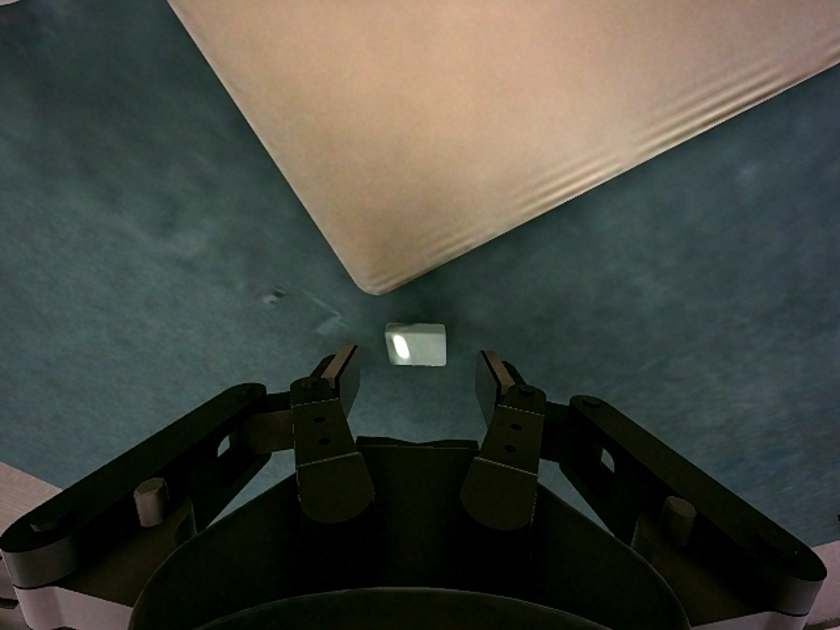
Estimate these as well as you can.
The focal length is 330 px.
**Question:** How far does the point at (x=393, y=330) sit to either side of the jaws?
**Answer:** 0.5 inches left

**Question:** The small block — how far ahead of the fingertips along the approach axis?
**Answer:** Approx. 0.5 inches

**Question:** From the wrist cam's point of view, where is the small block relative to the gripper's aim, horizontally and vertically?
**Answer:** 0.2 inches left; 0.1 inches up

